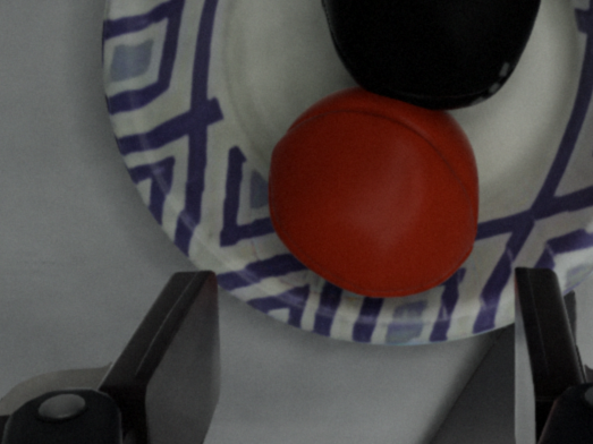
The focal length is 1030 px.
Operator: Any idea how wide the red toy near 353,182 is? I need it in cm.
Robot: approx. 5.5 cm
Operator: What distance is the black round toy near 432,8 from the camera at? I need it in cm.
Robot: approx. 24.6 cm
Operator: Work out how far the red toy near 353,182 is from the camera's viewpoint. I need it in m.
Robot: approx. 0.252 m
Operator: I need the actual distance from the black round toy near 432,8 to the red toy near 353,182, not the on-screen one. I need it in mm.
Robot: approx. 47 mm
